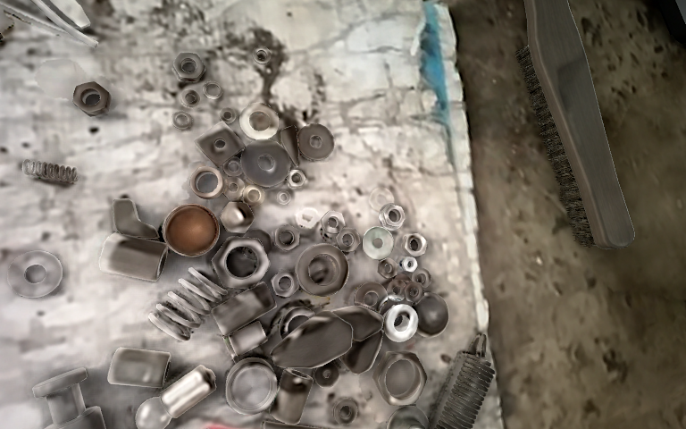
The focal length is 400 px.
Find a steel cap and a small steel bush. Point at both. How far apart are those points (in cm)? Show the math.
Steel cap: pixel (242, 388), depth ≈ 18.1 cm
Small steel bush: pixel (198, 171), depth ≈ 19.0 cm
Offset in the image plane ≈ 10.3 cm
Depth offset = 19.0 - 18.1 = 0.9 cm
Straight-line distance = √(offset in the image plane² + depth offset²) = √(10.3² + 0.9²) = 10.3 cm
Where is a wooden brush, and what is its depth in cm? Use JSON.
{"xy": [602, 212], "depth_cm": 23.4}
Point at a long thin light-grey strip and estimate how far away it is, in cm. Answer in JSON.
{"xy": [77, 34], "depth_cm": 18.7}
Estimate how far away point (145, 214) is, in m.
0.188
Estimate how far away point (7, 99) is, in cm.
18.0
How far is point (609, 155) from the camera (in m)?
0.241
